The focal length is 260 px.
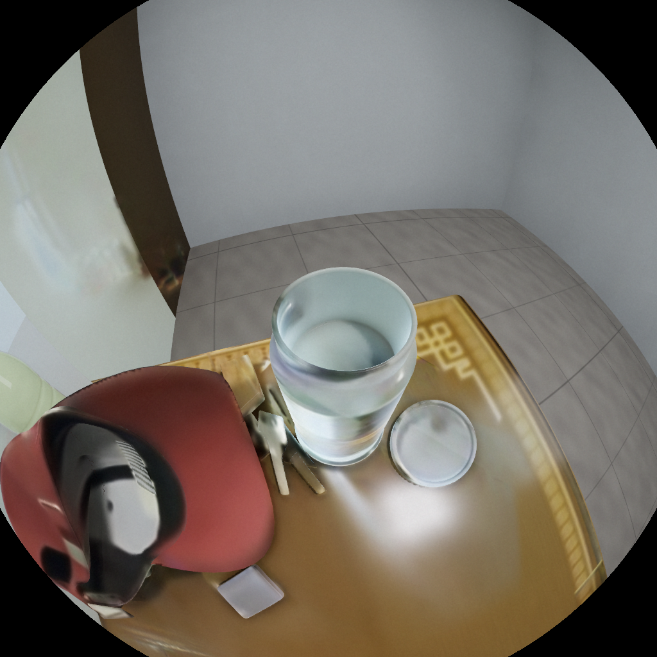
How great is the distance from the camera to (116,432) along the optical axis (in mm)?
141

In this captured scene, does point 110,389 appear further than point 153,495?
No

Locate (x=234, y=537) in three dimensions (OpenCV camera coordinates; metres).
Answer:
(-0.081, 0.179, 0.160)

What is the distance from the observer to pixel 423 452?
0.22m

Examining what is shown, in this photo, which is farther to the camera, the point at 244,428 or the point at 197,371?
the point at 244,428

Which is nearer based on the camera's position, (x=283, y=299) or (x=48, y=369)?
(x=283, y=299)

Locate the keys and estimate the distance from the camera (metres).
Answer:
(280, 441), 0.229 metres

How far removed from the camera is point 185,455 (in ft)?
0.56

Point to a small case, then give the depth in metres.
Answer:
[263,593], 0.132 metres

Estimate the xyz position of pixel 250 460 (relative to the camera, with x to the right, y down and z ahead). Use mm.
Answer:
(-72, 122, 211)

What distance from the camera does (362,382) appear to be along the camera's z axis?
0.11 metres

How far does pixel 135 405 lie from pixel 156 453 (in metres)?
0.04

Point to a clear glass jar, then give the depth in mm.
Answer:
(338, 330), 175 mm

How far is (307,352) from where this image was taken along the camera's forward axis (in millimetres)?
164

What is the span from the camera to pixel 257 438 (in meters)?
0.23

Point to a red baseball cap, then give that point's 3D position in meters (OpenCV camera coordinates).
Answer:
(195, 457), at (-0.112, 0.108, 0.179)

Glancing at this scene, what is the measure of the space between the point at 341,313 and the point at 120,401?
17.0cm

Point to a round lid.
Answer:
(435, 457)

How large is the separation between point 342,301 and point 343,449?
0.11m

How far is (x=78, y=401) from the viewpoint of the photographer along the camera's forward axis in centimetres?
10.8

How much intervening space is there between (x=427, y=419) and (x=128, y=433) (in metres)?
0.27

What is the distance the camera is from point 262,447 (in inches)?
8.97
